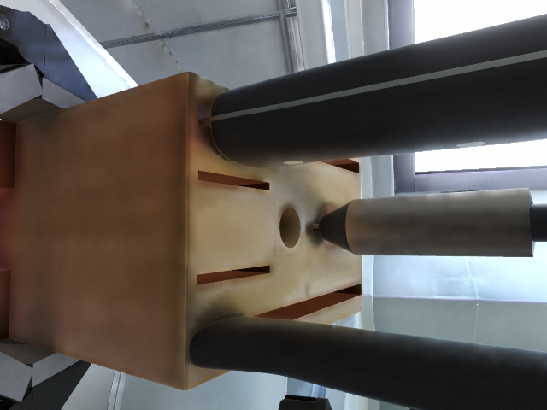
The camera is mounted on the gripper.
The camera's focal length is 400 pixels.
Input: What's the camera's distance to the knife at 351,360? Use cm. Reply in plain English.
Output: From the viewpoint of this photo, the knife at 351,360 is 7.2 centimetres away.
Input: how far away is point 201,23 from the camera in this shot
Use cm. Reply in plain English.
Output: From where the picture was taken, point 201,23 is about 92.2 centimetres away.
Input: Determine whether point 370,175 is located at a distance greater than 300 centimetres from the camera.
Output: No.
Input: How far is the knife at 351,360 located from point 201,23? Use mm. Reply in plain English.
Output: From the knife at 351,360 to point 201,23 it is 974 millimetres.
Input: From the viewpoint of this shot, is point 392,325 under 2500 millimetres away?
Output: Yes.
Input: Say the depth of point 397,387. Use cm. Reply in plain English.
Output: The range from the camera to point 397,387 is 6.7 centimetres.
